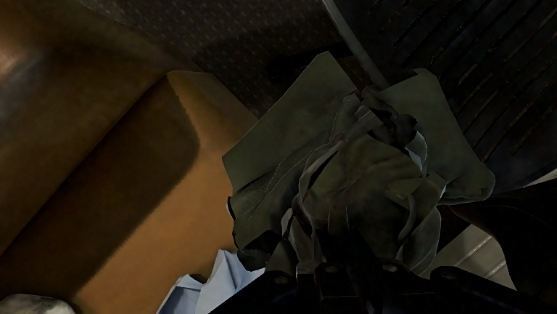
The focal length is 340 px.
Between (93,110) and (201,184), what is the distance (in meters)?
0.174

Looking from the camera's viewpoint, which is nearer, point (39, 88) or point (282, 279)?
point (282, 279)

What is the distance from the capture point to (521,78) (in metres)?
0.464

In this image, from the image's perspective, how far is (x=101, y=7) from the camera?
0.833 meters

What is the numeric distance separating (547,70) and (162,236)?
591 mm

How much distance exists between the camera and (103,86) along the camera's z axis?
32.9cm

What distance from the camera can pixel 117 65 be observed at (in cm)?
32.4

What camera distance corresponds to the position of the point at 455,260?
76.9 cm

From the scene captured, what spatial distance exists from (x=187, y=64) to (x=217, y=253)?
0.371 metres

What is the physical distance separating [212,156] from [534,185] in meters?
0.393

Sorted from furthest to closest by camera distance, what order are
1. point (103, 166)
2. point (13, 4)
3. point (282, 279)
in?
point (103, 166) > point (13, 4) > point (282, 279)

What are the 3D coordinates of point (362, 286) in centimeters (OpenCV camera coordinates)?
(3.3, 5.0, 13.1)

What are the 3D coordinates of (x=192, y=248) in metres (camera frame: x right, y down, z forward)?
(-0.127, 0.135, 0.500)

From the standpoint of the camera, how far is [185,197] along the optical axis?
48.3 cm

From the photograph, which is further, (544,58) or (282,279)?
(544,58)

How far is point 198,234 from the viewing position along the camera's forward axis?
495 mm

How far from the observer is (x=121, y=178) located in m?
0.477
